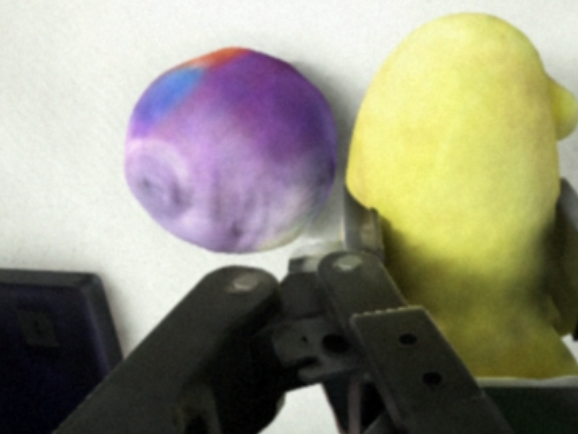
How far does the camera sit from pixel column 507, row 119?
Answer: 14.2 cm.
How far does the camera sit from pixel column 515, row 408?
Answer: 9.6 cm.
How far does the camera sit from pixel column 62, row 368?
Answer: 33.7 cm.
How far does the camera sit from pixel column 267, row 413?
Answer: 12.7 cm.
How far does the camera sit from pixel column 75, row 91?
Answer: 29.0 cm.
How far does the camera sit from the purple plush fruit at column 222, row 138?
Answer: 20.4 cm.
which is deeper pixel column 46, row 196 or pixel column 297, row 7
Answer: Pixel column 46, row 196.
